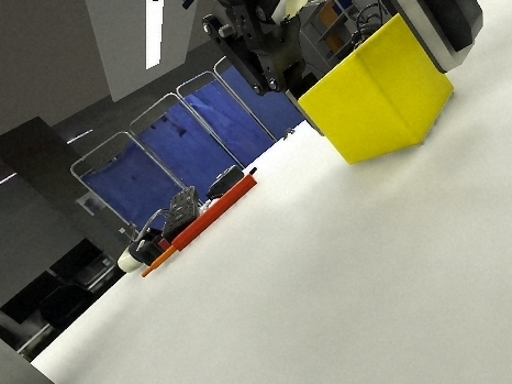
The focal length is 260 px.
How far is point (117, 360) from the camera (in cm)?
17.1
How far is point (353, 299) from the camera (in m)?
0.072
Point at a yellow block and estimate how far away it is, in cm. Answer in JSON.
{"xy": [369, 110], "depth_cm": 12.1}
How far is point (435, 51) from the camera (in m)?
0.091
